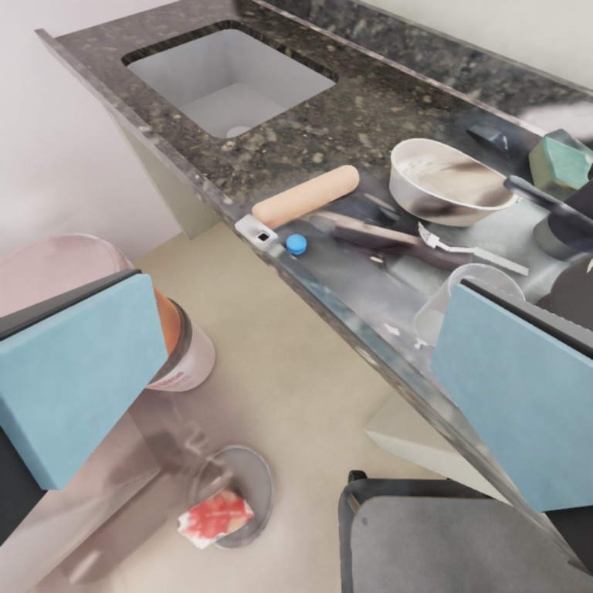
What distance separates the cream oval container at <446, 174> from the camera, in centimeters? 40.5 centimetres.
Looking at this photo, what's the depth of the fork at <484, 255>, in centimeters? 33.7 centimetres.
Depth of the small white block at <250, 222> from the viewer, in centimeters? 34.9 centimetres.
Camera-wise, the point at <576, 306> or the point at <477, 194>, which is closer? The point at <576, 306>.
